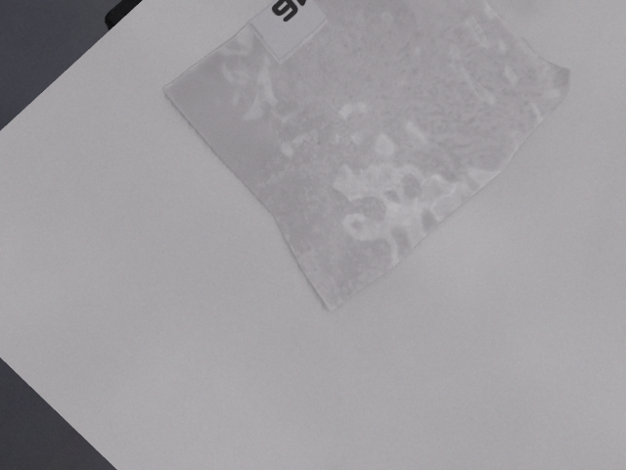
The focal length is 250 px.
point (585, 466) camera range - 184 mm
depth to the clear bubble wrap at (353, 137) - 196 mm
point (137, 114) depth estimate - 201 mm
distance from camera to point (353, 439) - 186 mm
